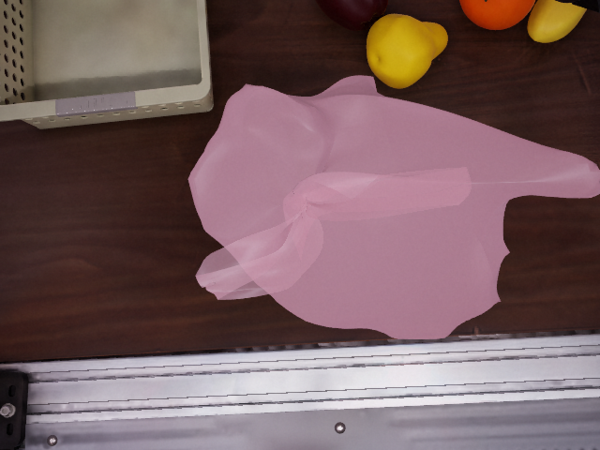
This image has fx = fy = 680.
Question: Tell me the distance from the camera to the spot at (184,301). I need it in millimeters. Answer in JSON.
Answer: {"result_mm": 662}

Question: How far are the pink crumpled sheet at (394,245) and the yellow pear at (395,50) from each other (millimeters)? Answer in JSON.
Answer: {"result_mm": 198}

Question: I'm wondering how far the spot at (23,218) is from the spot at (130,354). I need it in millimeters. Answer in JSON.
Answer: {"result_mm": 175}

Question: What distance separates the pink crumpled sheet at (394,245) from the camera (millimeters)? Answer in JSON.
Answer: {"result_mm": 541}

